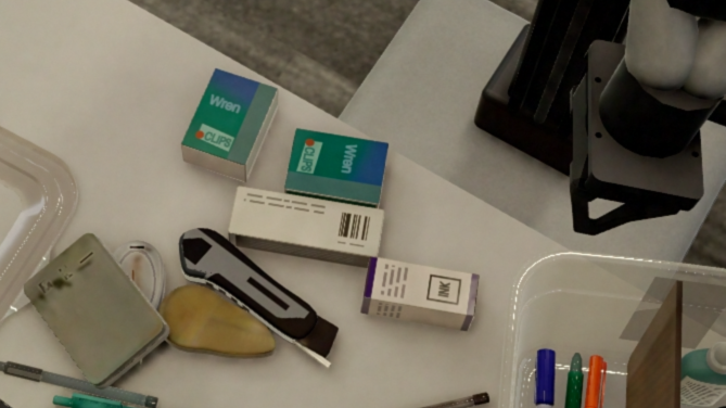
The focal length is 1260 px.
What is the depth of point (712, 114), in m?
0.705
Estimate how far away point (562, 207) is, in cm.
159.1
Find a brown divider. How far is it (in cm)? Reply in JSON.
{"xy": [665, 334], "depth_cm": 84.9}
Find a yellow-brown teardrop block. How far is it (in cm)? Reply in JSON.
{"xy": [241, 333], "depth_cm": 93.3}
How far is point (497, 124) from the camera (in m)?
1.594
